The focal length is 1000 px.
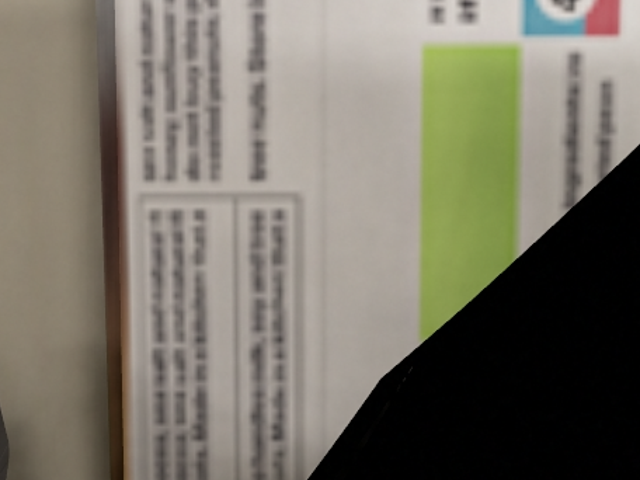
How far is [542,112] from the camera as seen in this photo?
0.478 feet

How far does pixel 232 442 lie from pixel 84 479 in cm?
2.9

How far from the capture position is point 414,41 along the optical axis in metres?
0.144

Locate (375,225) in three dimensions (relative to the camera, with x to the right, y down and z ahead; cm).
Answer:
(0.8, -0.2, 14.6)

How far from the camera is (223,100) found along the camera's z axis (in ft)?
0.473

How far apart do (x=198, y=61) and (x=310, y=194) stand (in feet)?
0.082

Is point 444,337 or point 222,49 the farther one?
point 222,49

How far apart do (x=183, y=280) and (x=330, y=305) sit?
0.022 meters

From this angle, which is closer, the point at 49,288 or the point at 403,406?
the point at 403,406

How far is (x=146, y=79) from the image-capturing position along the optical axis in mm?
144

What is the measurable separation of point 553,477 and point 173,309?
0.422 feet

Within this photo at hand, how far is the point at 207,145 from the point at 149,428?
0.043m

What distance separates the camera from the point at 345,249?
0.147 meters

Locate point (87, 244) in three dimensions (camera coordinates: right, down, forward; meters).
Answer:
(-0.037, 0.001, 0.157)

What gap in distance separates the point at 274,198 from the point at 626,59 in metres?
0.054

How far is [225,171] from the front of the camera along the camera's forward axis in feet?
0.476

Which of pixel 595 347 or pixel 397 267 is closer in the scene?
pixel 595 347

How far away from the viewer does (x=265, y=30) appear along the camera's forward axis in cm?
14.4

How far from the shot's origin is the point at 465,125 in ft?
0.478

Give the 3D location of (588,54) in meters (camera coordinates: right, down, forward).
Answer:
(0.038, -0.027, 0.145)

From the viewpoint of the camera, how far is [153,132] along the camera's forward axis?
0.144 meters
